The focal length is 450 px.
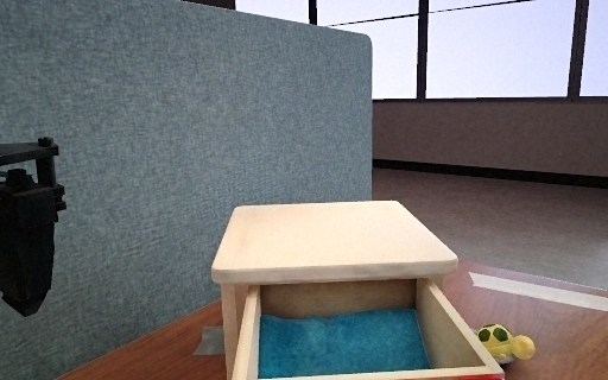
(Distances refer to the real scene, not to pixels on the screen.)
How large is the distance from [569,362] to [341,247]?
19.7 cm

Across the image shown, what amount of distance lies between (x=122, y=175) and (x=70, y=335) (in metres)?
0.130

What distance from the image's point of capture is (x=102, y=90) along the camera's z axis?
34.7 centimetres

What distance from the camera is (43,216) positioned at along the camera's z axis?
17.0cm

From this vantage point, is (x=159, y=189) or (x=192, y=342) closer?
(x=192, y=342)

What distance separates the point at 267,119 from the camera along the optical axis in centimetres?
49.6

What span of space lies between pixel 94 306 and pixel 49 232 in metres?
0.214

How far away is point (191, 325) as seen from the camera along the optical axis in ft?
1.306

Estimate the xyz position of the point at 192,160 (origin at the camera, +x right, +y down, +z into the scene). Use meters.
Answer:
(-0.104, -0.027, 0.422)

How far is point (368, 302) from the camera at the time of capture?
287 mm

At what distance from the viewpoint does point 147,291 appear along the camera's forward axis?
39.9cm

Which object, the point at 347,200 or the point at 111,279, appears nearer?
the point at 111,279

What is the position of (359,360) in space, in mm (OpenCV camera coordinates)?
(32, 100, 264)

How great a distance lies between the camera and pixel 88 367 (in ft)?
1.119

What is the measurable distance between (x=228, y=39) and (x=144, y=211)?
185mm

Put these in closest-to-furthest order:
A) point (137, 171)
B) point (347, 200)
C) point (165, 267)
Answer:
point (137, 171) < point (165, 267) < point (347, 200)

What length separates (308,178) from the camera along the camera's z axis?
567 mm
